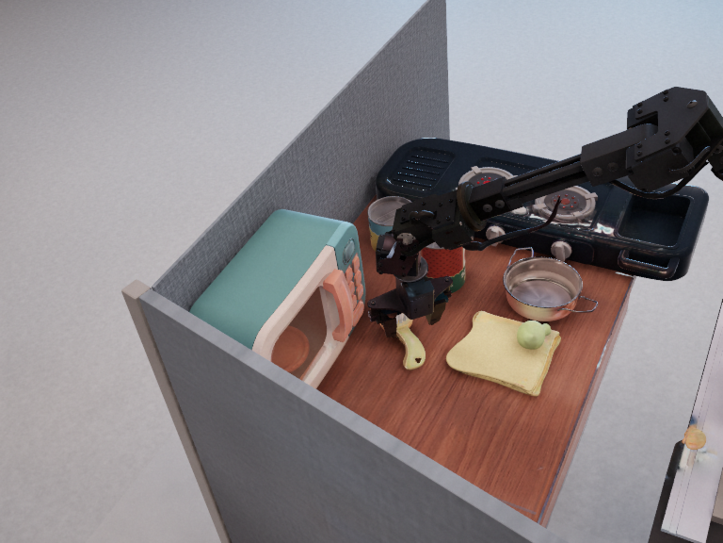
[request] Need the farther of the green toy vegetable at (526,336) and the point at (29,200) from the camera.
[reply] the point at (29,200)
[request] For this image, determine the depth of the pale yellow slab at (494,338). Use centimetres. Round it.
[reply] about 100 cm
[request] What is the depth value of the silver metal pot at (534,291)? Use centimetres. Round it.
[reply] about 106 cm
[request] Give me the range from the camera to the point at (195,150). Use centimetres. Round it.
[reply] about 273 cm
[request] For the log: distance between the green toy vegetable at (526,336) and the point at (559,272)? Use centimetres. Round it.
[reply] about 14 cm
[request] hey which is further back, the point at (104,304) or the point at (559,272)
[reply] the point at (104,304)
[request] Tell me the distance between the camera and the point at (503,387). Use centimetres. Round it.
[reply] about 95 cm
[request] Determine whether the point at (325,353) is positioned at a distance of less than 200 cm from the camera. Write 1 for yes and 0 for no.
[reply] 1
